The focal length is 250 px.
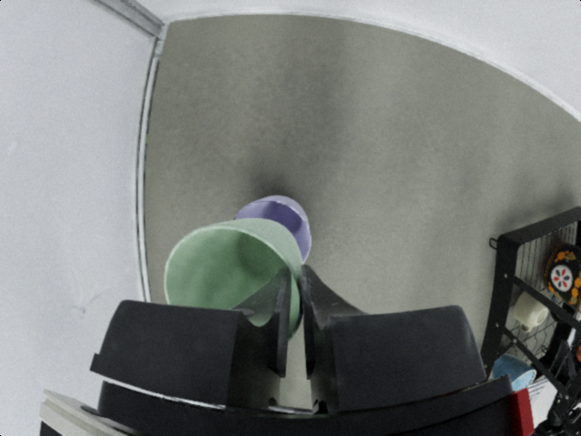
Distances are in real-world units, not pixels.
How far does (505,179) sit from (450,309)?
42.3 centimetres

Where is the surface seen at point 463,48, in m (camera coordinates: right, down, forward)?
(0.276, -0.270, 0.266)

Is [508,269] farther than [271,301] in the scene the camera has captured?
Yes

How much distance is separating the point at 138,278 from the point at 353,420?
1.712 ft

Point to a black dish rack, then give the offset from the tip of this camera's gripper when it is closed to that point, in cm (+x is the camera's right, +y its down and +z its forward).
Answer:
(502, 302), offset (33.2, 11.0, 14.2)

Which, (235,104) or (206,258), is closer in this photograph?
(206,258)

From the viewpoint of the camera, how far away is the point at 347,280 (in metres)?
0.352

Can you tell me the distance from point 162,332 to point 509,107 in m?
0.484

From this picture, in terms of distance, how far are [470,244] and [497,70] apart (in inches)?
11.56

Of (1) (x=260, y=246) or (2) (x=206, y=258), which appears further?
(1) (x=260, y=246)

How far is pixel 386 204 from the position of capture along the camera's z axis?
32.3cm

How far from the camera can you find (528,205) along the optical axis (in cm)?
29.6

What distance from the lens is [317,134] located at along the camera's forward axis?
31.2cm

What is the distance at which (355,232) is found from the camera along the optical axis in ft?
1.100

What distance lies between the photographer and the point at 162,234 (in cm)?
36.5

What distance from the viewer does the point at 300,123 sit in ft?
1.020

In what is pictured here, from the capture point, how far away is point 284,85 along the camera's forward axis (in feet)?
0.989

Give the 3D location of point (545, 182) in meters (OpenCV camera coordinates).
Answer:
(0.463, -0.065, 0.282)
